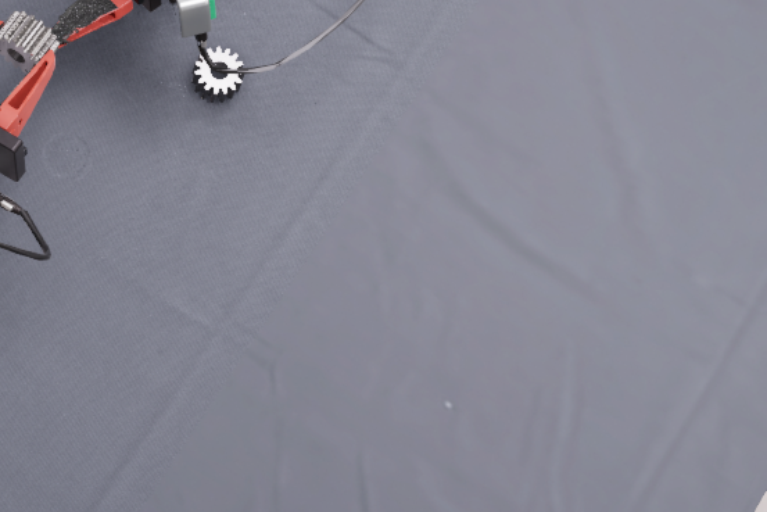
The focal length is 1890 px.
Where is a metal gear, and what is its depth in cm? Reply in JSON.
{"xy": [22, 46], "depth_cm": 135.4}
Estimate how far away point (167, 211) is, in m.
1.55
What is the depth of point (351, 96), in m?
1.60
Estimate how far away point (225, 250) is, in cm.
155.1
